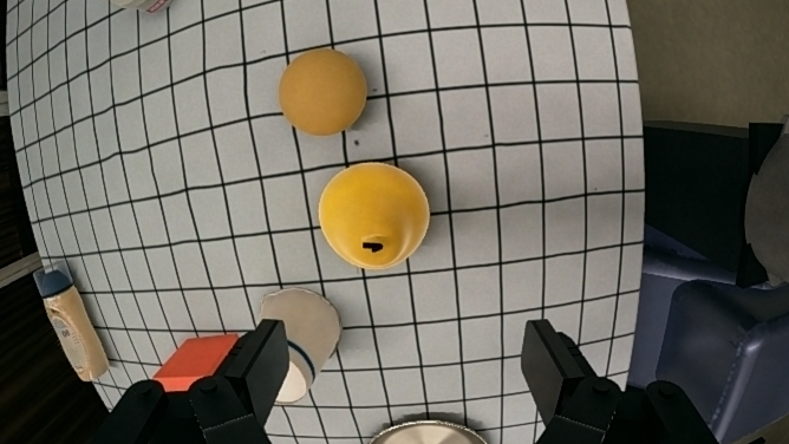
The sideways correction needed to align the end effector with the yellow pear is 0.8 cm left.
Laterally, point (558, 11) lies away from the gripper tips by 11.6 cm right.
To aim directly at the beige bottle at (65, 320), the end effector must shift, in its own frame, down.
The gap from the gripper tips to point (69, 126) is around 40.7 cm.
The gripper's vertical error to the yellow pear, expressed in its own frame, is 1.7 cm up.
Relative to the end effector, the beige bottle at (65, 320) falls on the left.
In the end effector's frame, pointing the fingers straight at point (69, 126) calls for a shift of 35.2 cm left and 9.7 cm up.
